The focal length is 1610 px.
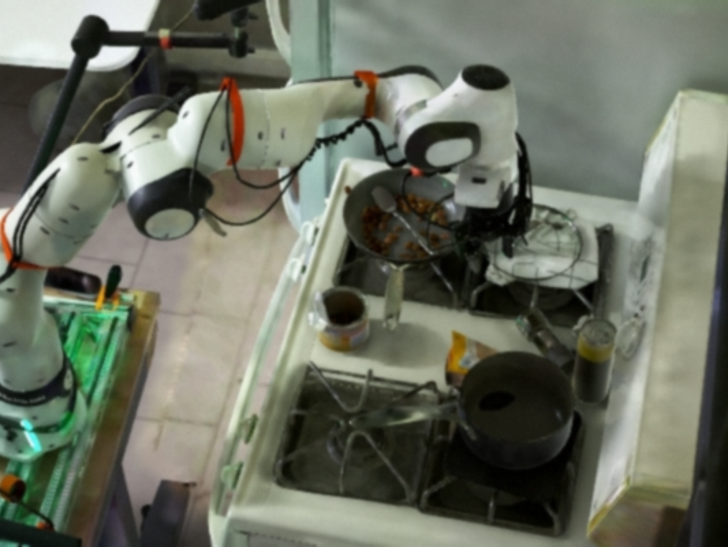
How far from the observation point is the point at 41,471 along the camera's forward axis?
2.624 meters

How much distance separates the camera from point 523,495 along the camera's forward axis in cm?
231.7

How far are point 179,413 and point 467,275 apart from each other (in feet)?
3.783

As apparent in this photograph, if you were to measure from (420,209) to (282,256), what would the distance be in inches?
48.98

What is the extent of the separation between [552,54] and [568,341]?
46.2cm

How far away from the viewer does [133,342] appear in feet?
9.176

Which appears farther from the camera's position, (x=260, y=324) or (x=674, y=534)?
(x=260, y=324)

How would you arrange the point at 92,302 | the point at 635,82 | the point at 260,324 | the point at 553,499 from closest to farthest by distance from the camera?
the point at 553,499, the point at 635,82, the point at 92,302, the point at 260,324

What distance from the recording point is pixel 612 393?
231.1cm

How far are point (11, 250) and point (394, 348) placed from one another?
61.9cm

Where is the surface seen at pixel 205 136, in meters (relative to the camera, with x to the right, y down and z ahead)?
(-0.213, -0.184, 2.164)

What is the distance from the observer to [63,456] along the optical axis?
2.596 metres

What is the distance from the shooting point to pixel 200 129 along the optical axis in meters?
2.163

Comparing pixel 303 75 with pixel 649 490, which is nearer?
pixel 649 490

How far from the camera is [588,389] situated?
2.452m

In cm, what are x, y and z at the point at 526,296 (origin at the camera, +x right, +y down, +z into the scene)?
(26.7, 3.7, 265.1)

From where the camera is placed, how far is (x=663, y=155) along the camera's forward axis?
251.8 centimetres
